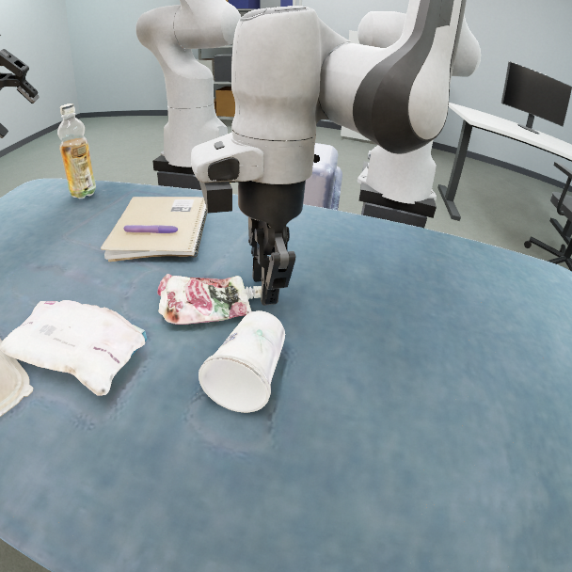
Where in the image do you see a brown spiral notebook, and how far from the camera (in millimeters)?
(159,211), 649 millimeters

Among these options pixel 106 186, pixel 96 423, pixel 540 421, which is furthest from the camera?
pixel 106 186

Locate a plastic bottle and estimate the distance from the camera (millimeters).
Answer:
(74, 155), 642 millimeters

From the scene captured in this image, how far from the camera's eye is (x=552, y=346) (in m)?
0.484

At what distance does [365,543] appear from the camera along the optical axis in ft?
0.875

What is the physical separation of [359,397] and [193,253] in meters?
0.323

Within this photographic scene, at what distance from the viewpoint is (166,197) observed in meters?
0.704

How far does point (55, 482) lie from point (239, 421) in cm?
19.5

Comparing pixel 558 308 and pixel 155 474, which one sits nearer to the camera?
pixel 155 474

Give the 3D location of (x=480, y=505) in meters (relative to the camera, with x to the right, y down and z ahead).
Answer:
(0.206, 0.213, 0.296)

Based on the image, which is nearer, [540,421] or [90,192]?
[540,421]

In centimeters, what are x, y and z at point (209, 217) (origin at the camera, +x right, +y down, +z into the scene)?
(-14.0, -12.8, 67.1)

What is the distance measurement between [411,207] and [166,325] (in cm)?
57.5

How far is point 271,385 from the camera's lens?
1.294 ft

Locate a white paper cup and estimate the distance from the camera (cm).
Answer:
(219,377), 37.9 cm

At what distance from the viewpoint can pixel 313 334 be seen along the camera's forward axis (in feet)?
1.515

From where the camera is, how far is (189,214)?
0.644m

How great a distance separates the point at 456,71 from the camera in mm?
604

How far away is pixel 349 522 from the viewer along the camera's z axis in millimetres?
282

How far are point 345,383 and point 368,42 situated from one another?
600 millimetres
